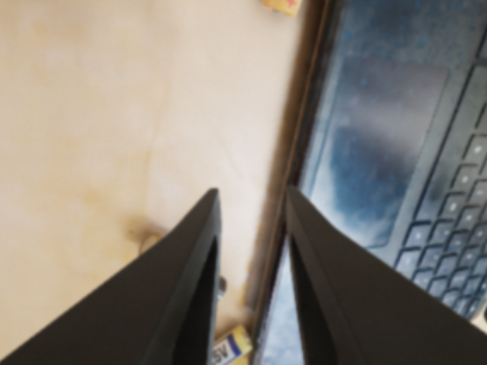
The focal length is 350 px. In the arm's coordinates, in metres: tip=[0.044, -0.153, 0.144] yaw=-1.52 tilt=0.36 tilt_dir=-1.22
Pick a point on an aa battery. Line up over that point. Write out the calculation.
Aa battery: pixel (229, 346)
Spot straight below the gripper: (214, 140)
Offset right in the picture ≈ -0.004 m
Offset up in the picture ≈ -0.126 m
Picture right, in the arm's axes = (cos(yaw), sin(yaw)) = (cos(-1.52), sin(-1.52)) = (0.051, -0.999)
Picture up, in the arm's axes = (-sin(yaw), cos(yaw)) = (0.999, 0.051)
Move = offset right × picture right + offset up × picture up = -0.004 × (0.051, -0.999) + (-0.126) × (0.999, 0.051) = (-0.126, -0.002) m
Target = tip + move = (0.044, -0.153) + (-0.126, -0.002) = (-0.082, -0.155) m
Length of the move = √((-0.126)² + (-0.002)²) = 0.126 m
Lined up before the move (within 0.02 m)? 0.126 ≥ 0.02, so no
